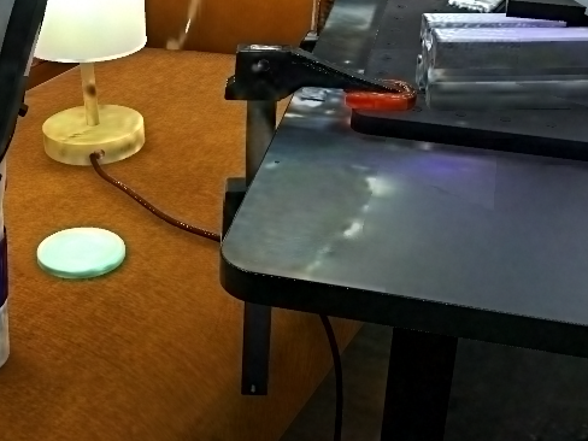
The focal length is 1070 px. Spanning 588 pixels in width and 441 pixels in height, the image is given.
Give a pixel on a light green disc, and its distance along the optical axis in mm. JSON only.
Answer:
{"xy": [72, 252], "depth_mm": 1022}

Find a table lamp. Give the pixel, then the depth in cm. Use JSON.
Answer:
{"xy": [80, 123], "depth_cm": 124.2}

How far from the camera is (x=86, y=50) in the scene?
3.692ft

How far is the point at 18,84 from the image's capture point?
578 mm

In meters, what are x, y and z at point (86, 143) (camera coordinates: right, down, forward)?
(-0.233, -0.086, 1.191)

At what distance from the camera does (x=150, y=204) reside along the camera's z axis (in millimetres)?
1100

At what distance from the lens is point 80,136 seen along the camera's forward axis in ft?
3.97

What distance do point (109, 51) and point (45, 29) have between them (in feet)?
0.23

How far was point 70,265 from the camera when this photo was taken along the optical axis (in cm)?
100.3

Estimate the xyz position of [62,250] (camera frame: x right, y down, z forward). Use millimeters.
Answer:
(-224, 29, 1027)

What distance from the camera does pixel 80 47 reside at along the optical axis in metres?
1.12

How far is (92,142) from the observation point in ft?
3.92

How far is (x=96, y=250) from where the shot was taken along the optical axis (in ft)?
3.37

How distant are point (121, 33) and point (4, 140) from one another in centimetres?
54.3
